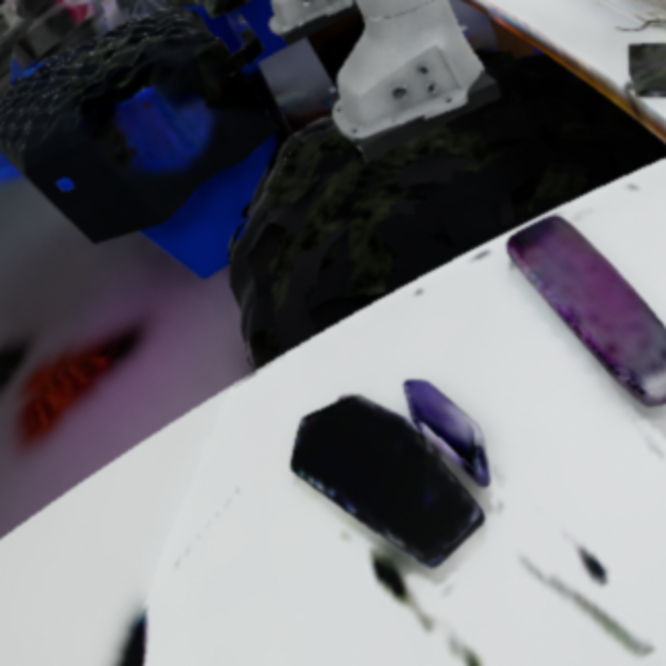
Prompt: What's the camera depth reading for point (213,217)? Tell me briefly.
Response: Close to 7 feet.

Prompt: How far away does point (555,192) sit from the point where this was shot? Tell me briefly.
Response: Somewhere near 4 feet.

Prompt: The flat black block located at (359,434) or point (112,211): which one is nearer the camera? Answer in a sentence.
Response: The flat black block located at (359,434) is nearer.

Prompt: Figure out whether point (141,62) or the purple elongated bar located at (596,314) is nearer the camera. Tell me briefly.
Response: The purple elongated bar located at (596,314).

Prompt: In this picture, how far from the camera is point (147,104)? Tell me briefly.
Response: Roughly 5 feet.

